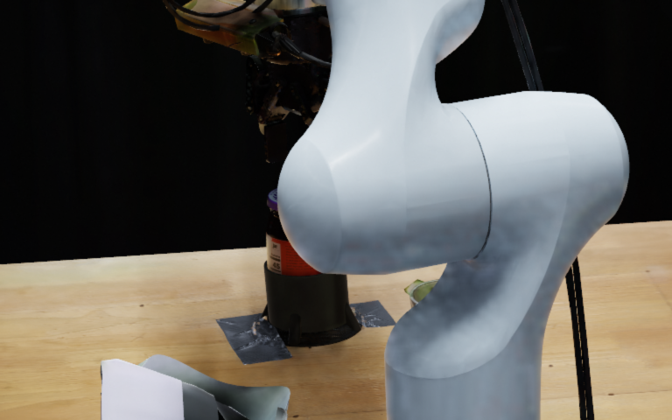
whether the black jar holder at x=304, y=303 is farther from the viewer than point x=612, y=45
(yes/no)
no
Camera distance of point x=224, y=152, in centimeters?
304
what is distance of point x=94, y=94 to the camera
[centimeters]
303
Looking at this photo, what's the depth of point x=420, y=205, in centimeters?
179
Checking: how far is point x=379, y=341 from my camera right now, in centimeters?
257
